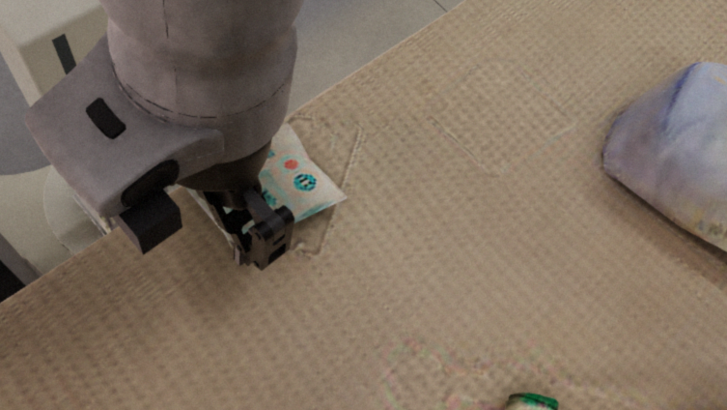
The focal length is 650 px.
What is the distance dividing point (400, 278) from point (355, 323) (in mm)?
53

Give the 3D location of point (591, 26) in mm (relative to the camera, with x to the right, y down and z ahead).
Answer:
(232, -182, 674)

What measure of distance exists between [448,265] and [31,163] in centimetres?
99.5

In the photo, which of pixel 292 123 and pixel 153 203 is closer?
pixel 153 203

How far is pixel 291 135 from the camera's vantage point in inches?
21.01

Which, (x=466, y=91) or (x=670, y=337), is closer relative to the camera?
(x=670, y=337)

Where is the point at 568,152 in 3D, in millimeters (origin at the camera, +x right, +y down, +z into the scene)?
(188, -48, 602)

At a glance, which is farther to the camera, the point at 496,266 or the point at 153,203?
the point at 496,266

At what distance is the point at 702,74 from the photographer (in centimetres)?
55.0

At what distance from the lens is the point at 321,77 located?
141.8 centimetres

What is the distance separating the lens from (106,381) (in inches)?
17.74

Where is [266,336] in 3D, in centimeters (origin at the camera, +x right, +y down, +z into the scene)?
(-7.3, 10.0, 48.3)

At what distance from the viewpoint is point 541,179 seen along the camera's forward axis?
0.585 metres

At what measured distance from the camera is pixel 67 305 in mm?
468

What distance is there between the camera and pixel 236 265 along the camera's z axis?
503mm

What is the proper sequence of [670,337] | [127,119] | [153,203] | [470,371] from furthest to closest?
1. [670,337]
2. [470,371]
3. [153,203]
4. [127,119]

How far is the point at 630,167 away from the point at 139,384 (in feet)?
1.460

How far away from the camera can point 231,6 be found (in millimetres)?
231

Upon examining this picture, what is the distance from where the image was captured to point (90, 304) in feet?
1.545

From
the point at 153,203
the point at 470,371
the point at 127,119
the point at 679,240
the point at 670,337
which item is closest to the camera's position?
the point at 127,119

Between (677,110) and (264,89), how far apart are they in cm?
39.0

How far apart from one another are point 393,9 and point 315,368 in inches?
47.60

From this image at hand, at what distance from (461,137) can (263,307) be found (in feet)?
0.775
